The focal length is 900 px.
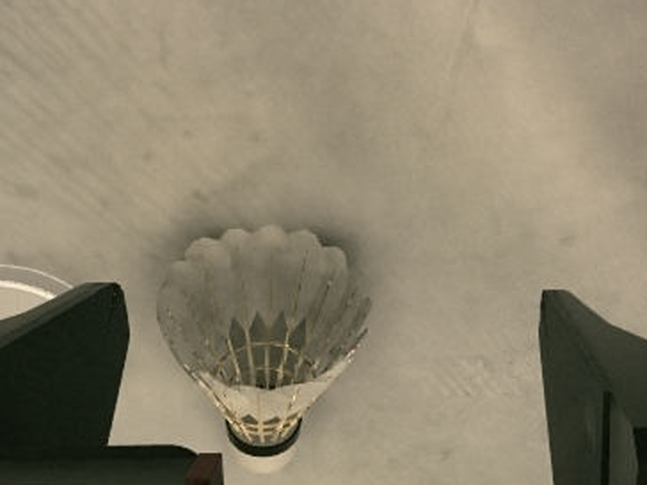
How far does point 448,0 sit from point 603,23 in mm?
47

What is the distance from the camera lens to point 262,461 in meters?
0.310

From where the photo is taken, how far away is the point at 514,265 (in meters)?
0.304

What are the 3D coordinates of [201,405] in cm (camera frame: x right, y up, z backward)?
(-4.4, -6.0, -33.1)

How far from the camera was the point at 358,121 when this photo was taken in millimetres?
272

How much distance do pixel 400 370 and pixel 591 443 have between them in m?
0.201

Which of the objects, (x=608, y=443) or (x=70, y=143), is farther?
(x=70, y=143)

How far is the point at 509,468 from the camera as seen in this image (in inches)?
14.09

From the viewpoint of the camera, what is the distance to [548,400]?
0.555 feet

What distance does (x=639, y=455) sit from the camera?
0.103 m

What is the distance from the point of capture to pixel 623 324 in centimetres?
32.0

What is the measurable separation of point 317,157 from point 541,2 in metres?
0.080

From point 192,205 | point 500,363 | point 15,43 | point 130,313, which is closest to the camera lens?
point 15,43

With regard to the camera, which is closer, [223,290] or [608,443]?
[608,443]

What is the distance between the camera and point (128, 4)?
0.251 m

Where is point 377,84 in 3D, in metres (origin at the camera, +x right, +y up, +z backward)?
(0.016, 0.047, -0.266)

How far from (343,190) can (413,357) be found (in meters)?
0.075

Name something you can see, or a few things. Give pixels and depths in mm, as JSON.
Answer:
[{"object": "white shuttlecock", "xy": [271, 441], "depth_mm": 307}]
